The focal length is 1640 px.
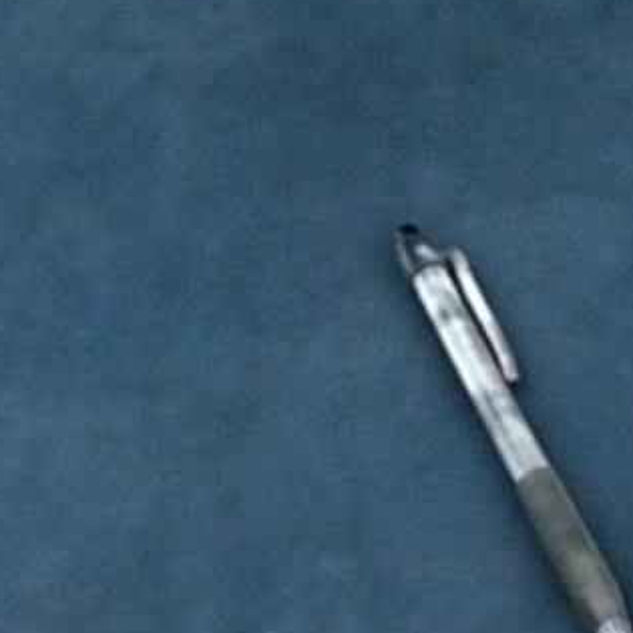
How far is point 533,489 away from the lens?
363mm

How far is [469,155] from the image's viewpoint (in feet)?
1.495

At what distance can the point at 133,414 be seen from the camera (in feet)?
1.323

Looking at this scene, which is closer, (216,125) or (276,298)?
(276,298)

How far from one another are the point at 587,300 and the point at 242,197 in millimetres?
102

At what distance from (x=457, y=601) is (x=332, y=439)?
0.181ft

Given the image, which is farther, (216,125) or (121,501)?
(216,125)

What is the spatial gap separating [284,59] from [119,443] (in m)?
0.150

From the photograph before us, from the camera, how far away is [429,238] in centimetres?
42.3

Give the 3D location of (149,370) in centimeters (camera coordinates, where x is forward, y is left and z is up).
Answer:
(41.3, 4.2, -1.4)

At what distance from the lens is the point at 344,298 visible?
42.3 centimetres

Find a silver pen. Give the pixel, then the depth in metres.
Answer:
[571, 543], 0.351 metres

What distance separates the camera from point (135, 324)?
0.424m

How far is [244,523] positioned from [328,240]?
94 mm

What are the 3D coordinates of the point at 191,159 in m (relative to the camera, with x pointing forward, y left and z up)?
(0.467, 0.035, 0.044)

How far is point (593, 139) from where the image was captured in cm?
45.5

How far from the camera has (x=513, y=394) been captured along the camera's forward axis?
0.394m
